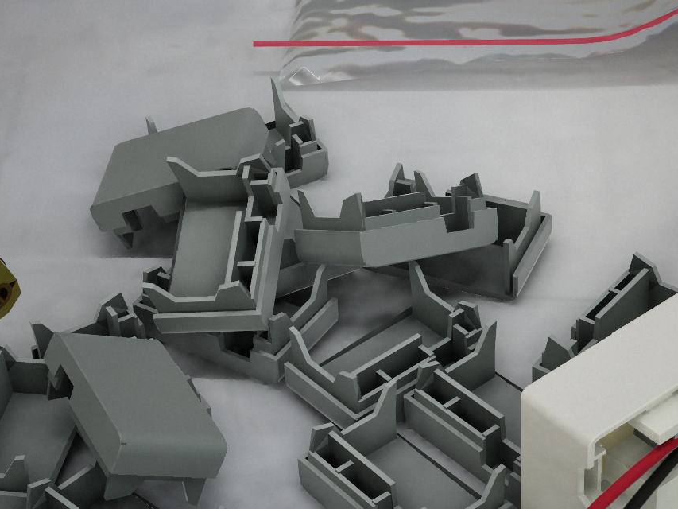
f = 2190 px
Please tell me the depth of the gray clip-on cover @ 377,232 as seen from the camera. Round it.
48 centimeters
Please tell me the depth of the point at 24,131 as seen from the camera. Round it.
57 centimeters
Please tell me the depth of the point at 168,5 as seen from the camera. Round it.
61 centimeters
